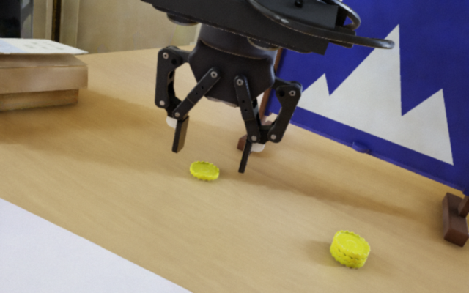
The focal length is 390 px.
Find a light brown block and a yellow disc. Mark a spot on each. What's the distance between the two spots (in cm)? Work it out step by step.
Light brown block: pixel (38, 71), depth ~ 43.8 cm
Yellow disc: pixel (209, 173), depth ~ 42.3 cm
Offset in the image plane ~ 22.3 cm
Depth offset = 43.8 - 42.3 = 1.5 cm
Distance = sqrt(offset in the image plane**2 + depth offset**2) = sqrt(22.3**2 + 1.5**2) = 22.4 cm
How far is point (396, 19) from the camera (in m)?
0.421
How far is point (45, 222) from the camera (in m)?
0.299
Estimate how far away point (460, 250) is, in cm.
41.3
